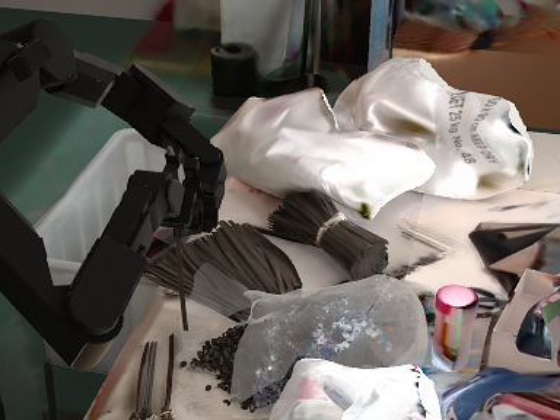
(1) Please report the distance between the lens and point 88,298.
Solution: 1.63 m
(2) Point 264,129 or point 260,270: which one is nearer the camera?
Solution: Point 260,270
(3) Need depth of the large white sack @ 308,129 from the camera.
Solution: 2.74 m
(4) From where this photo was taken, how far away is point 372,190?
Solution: 2.59 m
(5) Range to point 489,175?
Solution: 2.74 m
